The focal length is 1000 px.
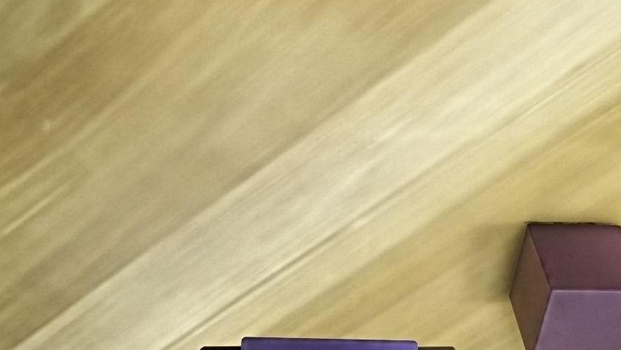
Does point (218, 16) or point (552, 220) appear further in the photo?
point (552, 220)

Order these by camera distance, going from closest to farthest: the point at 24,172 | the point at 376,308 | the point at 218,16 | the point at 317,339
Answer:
the point at 317,339 < the point at 218,16 < the point at 24,172 < the point at 376,308

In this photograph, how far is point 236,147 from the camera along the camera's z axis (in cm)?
23.5

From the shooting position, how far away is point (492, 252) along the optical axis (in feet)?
0.85

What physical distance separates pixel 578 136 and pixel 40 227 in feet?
0.43

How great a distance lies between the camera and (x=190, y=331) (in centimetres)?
26.9

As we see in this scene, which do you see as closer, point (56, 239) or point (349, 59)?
point (349, 59)

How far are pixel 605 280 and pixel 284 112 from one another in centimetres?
8.6

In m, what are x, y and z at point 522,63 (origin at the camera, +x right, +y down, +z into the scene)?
(0.048, -0.025, 0.226)

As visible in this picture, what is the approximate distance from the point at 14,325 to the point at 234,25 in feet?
0.34

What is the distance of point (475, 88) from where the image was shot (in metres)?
0.23

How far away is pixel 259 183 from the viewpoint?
0.24 metres

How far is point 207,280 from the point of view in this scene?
25.9 centimetres

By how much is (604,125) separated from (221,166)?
0.301 ft

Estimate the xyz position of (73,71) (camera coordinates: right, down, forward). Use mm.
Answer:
(-51, -22, 221)

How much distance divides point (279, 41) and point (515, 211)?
3.02 inches

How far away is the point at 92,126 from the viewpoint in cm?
22.9

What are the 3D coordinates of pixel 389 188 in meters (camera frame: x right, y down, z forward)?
(0.019, 0.003, 0.245)

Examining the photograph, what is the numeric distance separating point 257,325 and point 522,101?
0.307 ft

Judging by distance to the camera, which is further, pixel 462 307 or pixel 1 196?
pixel 462 307

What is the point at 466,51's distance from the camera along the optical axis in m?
0.22

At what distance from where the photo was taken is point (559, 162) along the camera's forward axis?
243 mm

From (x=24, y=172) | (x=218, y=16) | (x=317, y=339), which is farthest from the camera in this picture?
(x=24, y=172)
